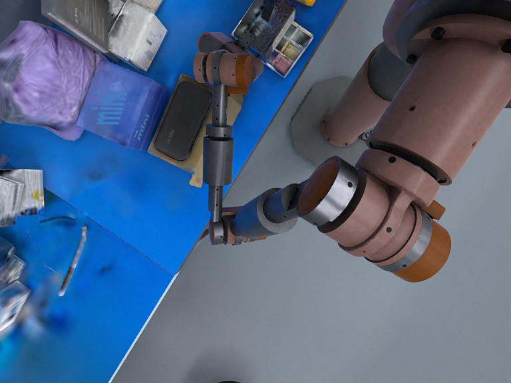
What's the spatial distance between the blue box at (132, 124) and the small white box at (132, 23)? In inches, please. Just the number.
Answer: 10.6
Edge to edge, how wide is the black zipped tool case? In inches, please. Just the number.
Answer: 4.2
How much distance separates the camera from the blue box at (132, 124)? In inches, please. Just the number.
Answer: 30.5
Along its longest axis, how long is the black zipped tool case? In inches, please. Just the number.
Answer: 8.2
